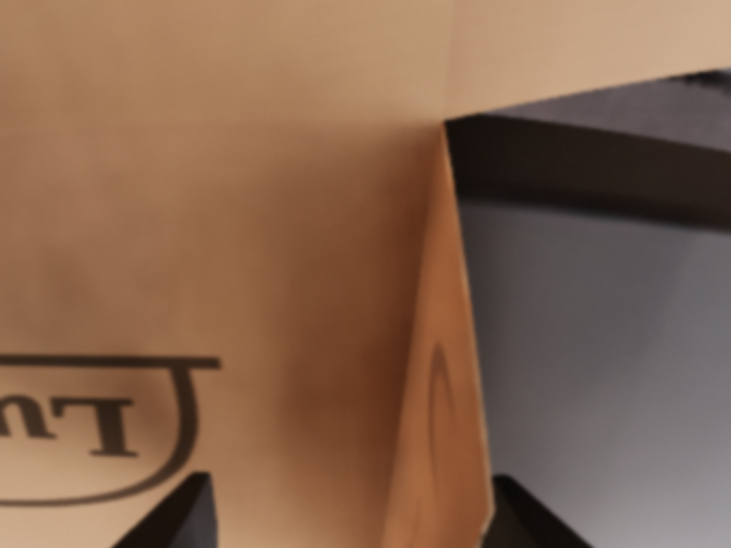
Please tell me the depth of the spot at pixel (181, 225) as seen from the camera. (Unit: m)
0.081
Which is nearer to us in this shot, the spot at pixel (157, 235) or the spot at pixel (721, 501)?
spot at pixel (157, 235)
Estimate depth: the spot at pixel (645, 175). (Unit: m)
0.090
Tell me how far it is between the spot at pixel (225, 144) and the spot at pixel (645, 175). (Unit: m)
0.053
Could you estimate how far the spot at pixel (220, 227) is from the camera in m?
0.081
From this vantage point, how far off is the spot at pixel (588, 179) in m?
0.087
